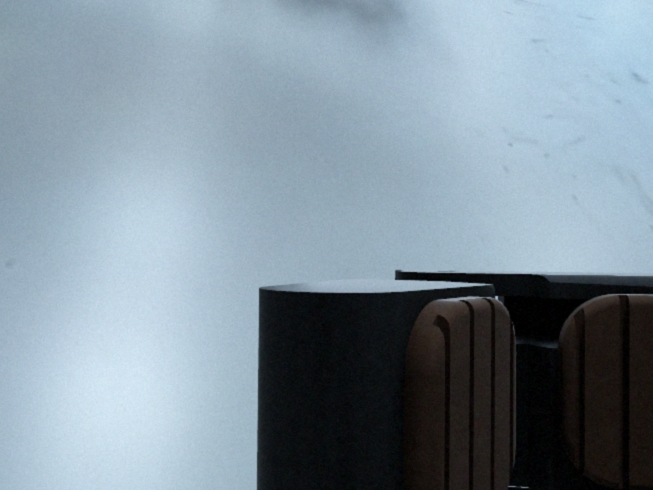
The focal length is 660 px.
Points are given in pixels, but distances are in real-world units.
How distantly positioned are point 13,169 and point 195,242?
91 millimetres

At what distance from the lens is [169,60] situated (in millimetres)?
395

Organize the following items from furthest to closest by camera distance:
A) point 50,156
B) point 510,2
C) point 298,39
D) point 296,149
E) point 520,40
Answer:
point 510,2
point 520,40
point 298,39
point 296,149
point 50,156

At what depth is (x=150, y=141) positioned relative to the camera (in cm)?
33.4

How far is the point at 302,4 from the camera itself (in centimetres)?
49.8

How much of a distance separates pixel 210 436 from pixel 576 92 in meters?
0.399

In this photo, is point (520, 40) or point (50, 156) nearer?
point (50, 156)

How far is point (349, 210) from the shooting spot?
0.332m

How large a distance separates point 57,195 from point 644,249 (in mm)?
307

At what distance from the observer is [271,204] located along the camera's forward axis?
0.321 metres

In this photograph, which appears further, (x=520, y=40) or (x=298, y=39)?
(x=520, y=40)

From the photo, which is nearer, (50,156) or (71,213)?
(71,213)

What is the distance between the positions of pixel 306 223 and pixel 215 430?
0.120m

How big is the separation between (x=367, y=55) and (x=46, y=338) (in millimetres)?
309

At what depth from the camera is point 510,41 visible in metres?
0.541

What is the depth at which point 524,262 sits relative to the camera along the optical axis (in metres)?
0.336

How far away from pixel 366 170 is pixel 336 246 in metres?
0.068

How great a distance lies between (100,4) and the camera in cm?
42.4

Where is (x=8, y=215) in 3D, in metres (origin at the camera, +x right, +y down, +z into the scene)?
(-0.134, -0.012, 0.274)

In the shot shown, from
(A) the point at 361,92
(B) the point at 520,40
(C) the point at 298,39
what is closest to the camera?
(A) the point at 361,92

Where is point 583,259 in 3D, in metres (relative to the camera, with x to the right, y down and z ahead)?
(0.134, 0.008, 0.350)

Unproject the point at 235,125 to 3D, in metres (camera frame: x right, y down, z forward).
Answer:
(-0.050, -0.066, 0.362)

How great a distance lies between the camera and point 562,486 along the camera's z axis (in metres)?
0.063
